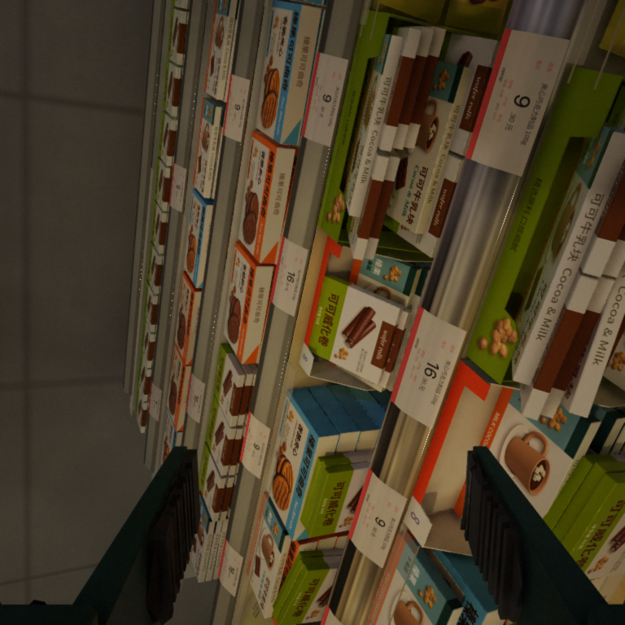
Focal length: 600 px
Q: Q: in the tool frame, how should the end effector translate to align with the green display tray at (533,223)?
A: 14.0 centimeters right and 6.0 centimeters up.
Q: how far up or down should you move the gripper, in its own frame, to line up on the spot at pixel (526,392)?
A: 4.8 centimeters down.
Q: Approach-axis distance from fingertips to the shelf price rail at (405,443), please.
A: 29.2 centimeters.
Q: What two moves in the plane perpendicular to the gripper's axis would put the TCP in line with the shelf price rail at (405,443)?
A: 7.2 centimeters right and 12.6 centimeters down.
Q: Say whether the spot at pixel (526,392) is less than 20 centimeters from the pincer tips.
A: Nope.
